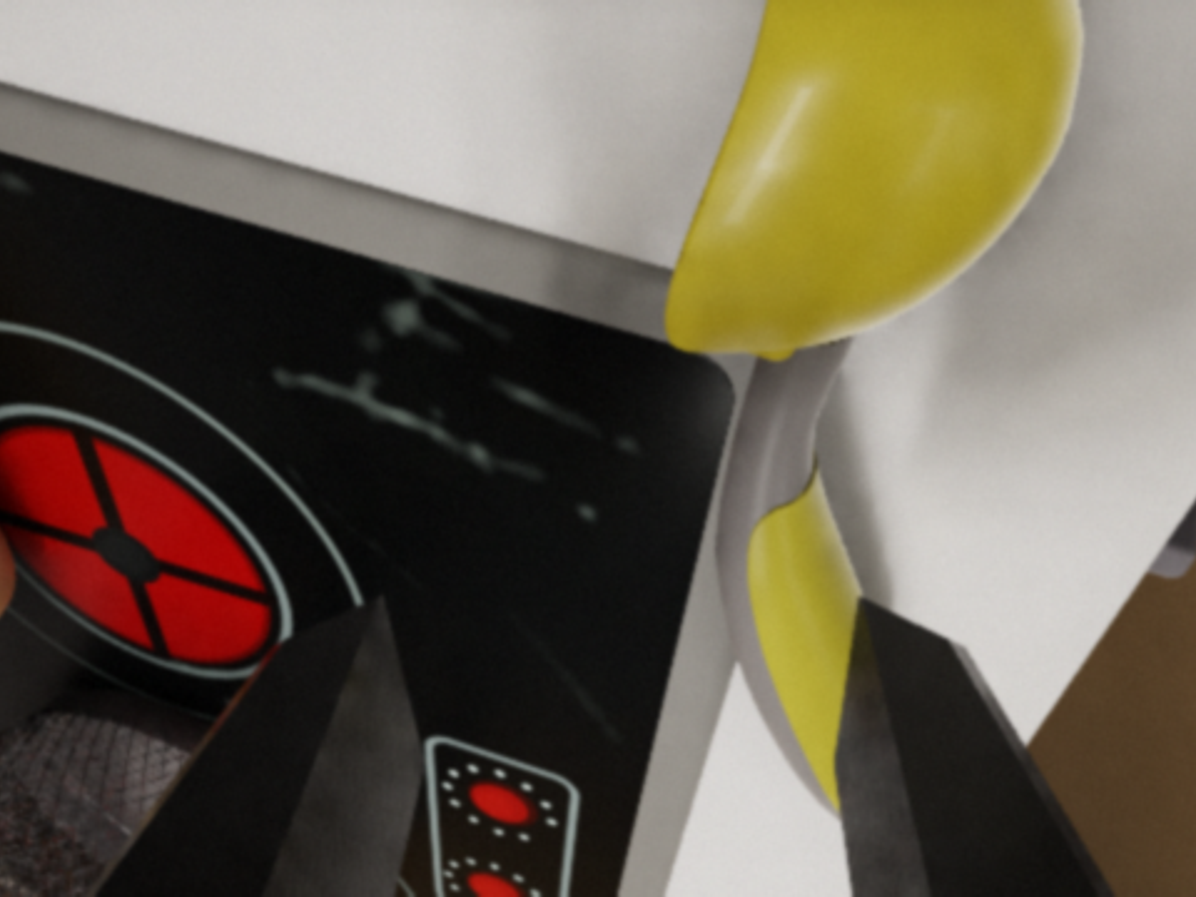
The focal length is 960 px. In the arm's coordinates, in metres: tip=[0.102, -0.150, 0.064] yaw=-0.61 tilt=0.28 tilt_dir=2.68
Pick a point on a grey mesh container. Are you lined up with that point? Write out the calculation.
Grey mesh container: at (85, 718)
Spot straight below the gripper: (723, 439)
Error right in the image ≈ -0.134 m
Error up in the image ≈ -0.096 m
Image right, in the arm's axes = (cos(yaw), sin(yaw)) = (cos(-0.61), sin(-0.61)) = (0.820, -0.573)
Image up, in the arm's axes = (-sin(yaw), cos(yaw)) = (0.573, 0.820)
Move = error right * image right + error up * image up = -0.134 * (0.820, -0.573) + (-0.096) * (0.573, 0.820) = (-0.165, -0.002) m
Goal = tip + move = (0.102, -0.150) + (-0.165, -0.002) = (-0.063, -0.152) m
Distance to move = sqrt((-0.165)^2 + (-0.002)^2) = 0.165 m
Lined up (within 0.02 m)? 0.165 >= 0.02, so no
